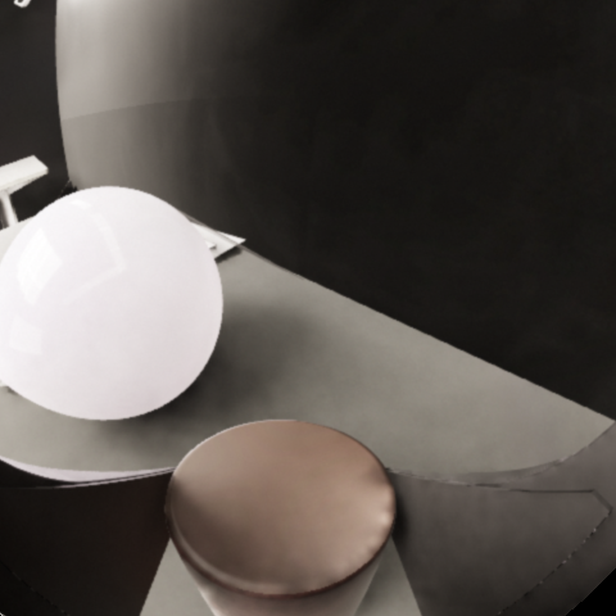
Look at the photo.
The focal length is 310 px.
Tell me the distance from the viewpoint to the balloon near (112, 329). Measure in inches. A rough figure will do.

5 inches

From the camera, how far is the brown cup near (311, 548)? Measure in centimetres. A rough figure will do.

6 centimetres

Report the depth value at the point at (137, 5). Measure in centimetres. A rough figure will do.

66 centimetres

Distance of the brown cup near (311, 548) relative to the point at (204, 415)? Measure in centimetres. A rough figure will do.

18 centimetres

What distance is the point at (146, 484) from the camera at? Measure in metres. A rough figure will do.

0.07 metres

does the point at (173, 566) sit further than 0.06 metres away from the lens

Yes

